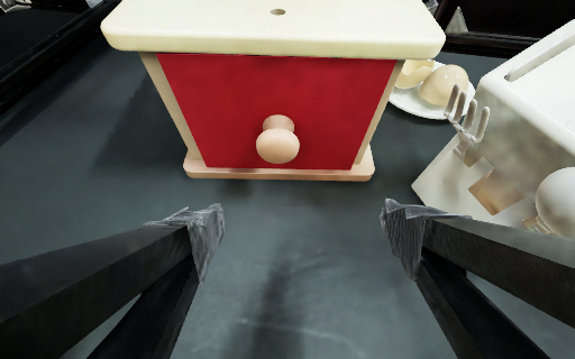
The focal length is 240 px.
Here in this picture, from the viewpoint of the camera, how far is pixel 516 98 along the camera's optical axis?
8.9 cm

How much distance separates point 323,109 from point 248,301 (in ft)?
0.40

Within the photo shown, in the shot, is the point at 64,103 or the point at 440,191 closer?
the point at 440,191

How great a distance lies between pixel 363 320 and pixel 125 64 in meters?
0.34

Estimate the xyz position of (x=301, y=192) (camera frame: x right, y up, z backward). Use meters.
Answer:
(0.011, -0.010, -0.185)

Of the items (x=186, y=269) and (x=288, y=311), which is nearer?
(x=186, y=269)

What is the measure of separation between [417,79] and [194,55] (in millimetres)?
209

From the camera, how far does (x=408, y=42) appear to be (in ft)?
0.33

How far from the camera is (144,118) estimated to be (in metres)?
0.23

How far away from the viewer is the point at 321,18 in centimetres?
10.8

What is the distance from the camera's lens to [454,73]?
21.5 cm

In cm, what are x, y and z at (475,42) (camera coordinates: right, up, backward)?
(23.0, 16.8, -29.0)

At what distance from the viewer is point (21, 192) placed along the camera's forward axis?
17.9cm

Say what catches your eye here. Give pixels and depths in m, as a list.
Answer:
- toy fork (461, 145): 0.133 m

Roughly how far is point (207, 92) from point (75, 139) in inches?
6.58

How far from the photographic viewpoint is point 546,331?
137 mm

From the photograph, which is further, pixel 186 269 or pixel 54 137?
pixel 54 137

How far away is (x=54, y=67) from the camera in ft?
0.86
